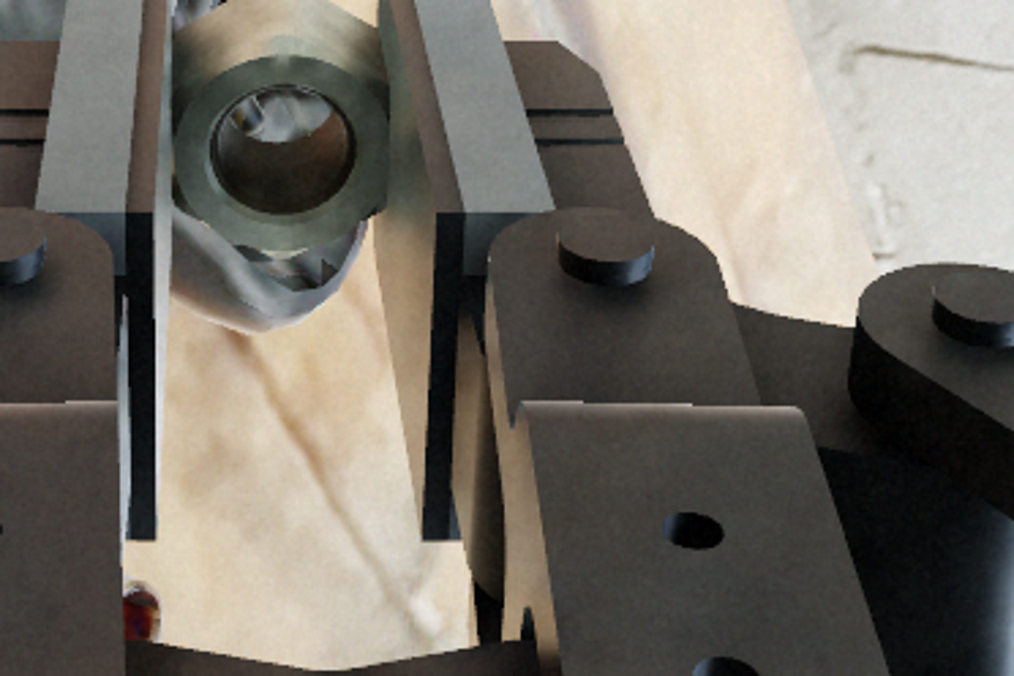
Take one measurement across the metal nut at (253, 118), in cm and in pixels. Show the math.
True size ≈ 1.4 cm
Opposite edges: (171, 118), (389, 118)
Size in pixels = 389 - 171 = 218 px
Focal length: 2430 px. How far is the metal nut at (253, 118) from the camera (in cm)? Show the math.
Distance from the camera = focal length * true size / size in pixels = 2430 * 1.4 / 218 = 15.6 cm
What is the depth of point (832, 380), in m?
0.125
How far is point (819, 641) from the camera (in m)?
0.091
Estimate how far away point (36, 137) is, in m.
0.150
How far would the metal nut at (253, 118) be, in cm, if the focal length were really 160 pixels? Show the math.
Distance from the camera = focal length * true size / size in pixels = 160 * 1.4 / 218 = 1.0 cm
